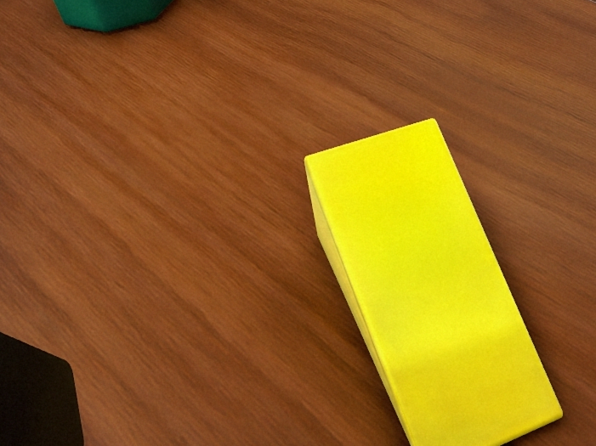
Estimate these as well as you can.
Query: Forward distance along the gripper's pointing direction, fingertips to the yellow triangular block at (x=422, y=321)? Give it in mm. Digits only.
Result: 46
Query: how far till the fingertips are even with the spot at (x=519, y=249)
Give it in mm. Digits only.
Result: 74
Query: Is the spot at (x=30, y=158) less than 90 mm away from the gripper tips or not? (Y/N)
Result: N
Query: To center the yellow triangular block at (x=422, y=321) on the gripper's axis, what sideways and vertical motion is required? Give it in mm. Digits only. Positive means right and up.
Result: (4, -13)
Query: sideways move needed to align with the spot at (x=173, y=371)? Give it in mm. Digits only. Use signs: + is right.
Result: -46
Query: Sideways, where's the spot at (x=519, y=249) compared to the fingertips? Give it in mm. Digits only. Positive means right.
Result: 28
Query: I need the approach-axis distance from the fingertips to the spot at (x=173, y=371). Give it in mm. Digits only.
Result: 49
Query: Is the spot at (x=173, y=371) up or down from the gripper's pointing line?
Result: down
